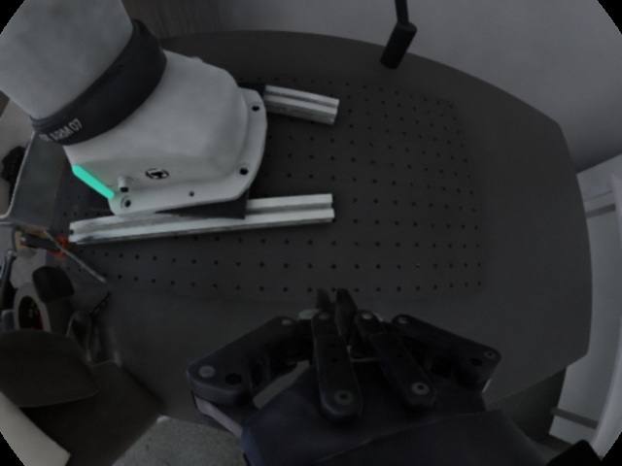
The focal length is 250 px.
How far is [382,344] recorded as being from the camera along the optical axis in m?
0.091

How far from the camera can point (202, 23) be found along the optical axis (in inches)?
18.23

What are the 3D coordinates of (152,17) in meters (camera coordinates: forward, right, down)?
(0.408, -0.424, -0.574)

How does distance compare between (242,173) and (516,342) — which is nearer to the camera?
(242,173)

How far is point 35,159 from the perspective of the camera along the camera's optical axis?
278mm

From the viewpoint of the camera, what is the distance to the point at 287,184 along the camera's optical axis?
0.282 m

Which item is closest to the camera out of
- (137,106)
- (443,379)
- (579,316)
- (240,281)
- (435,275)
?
(443,379)

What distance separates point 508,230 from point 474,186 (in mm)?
100

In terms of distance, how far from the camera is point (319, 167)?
11.40 inches

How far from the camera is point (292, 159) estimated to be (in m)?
0.288

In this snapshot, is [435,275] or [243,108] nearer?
[243,108]

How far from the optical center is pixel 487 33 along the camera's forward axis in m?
0.538

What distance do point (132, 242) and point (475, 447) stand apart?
32.9 centimetres

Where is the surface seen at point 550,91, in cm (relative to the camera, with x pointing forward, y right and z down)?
(67.2, 111.7, -66.0)

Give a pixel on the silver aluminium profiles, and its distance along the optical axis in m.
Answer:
(142, 228), 0.231 m

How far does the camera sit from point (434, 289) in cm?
27.6

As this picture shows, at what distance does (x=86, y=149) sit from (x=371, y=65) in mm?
409

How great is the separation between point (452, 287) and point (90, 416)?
41.8cm
